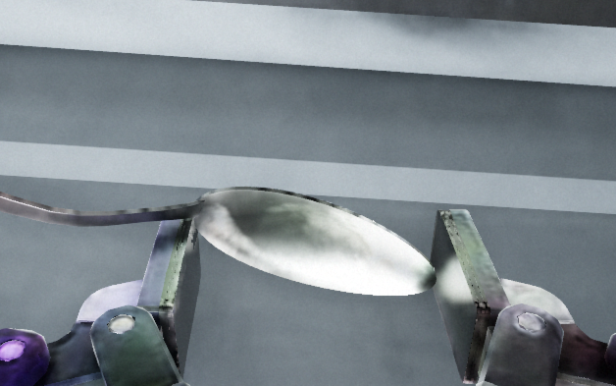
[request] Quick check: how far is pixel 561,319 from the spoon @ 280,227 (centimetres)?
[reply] Approximately 6.7 cm.
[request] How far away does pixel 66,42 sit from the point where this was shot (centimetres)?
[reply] Approximately 25.5 cm.
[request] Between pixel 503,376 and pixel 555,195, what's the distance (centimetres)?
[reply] Approximately 13.9 cm.
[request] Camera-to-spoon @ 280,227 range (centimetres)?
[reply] Approximately 16.2 cm.
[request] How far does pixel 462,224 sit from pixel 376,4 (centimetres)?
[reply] Approximately 5.6 cm.
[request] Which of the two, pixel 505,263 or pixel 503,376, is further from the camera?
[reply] Pixel 505,263.
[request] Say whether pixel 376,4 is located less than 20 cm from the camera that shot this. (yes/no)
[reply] Yes.
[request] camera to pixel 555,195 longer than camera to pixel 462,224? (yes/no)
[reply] Yes.
